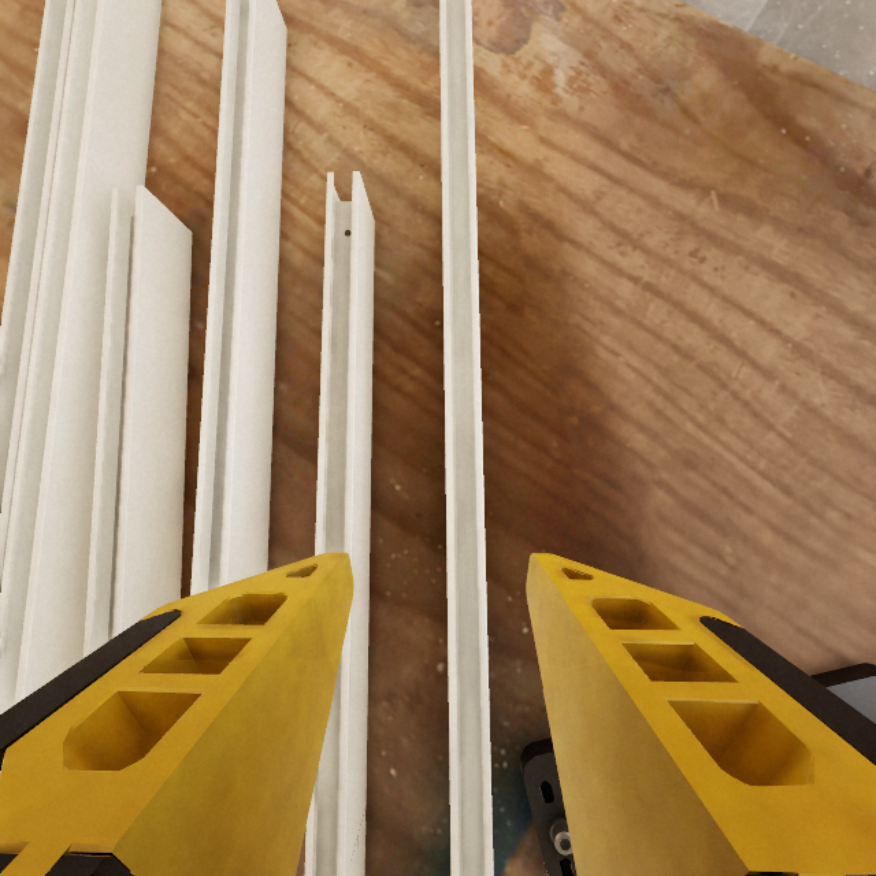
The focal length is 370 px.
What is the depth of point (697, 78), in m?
0.246
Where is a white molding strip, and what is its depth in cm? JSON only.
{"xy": [459, 286], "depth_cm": 20.5}
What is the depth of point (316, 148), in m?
0.251
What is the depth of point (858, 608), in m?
0.202
